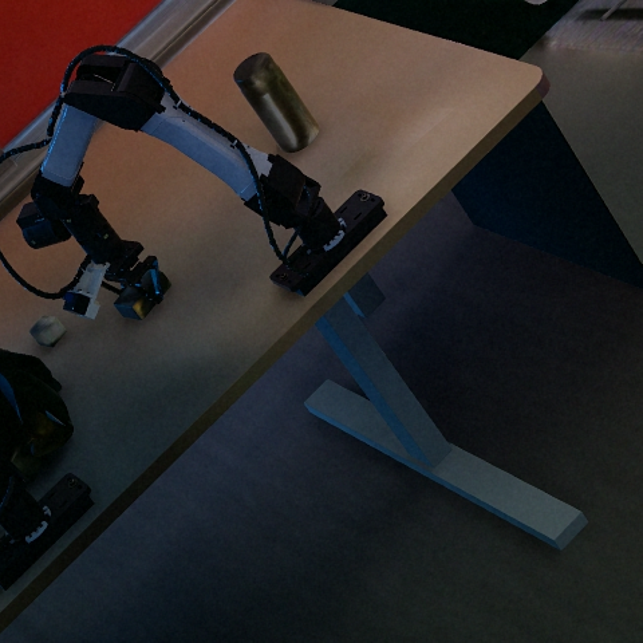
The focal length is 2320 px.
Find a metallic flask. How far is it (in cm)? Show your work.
Location: (279, 98)
Endpoints: (246, 58), (306, 147)
Apparent span = √((306 − 246)² + (147 − 58)²) = 107 px
Physical span ≈ 17.4 cm
Depth = focal length × physical span ÷ apparent span = 2320 × 17.4 ÷ 107 = 377.3 cm
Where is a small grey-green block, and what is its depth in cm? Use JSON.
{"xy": [43, 328], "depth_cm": 374.3}
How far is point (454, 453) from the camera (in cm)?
417.9
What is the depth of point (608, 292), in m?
4.320
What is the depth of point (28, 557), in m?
3.341
